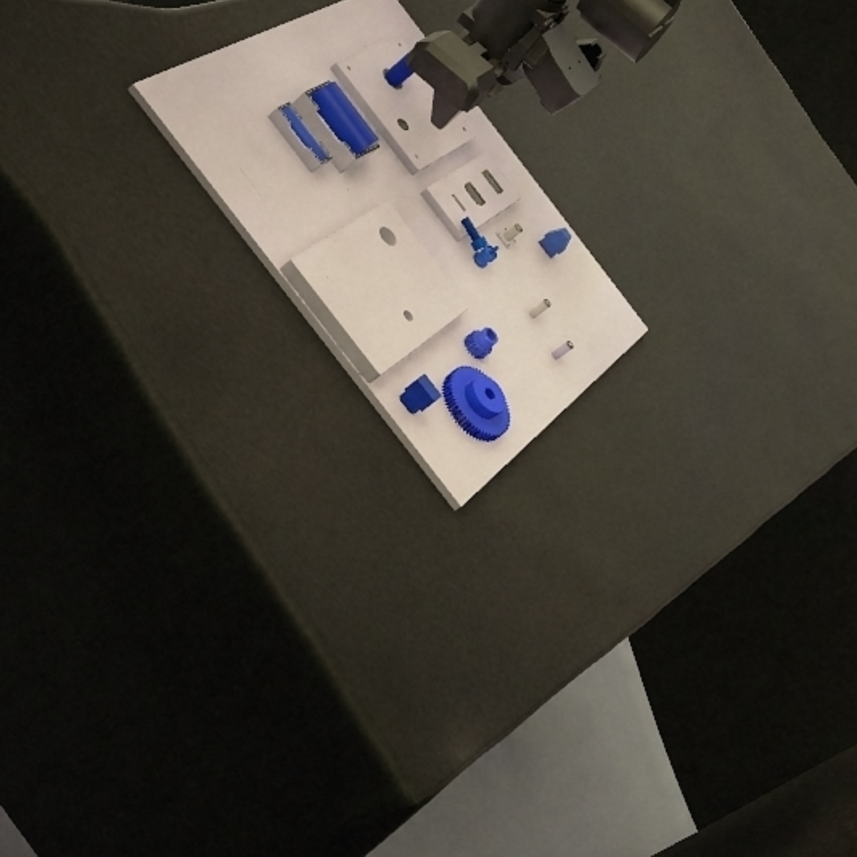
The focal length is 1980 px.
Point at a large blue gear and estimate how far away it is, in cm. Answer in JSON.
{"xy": [484, 415], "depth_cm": 150.5}
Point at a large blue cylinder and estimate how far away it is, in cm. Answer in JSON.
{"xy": [336, 110], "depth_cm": 154.2}
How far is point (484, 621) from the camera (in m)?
1.414
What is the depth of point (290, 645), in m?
1.284
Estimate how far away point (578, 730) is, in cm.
264.9
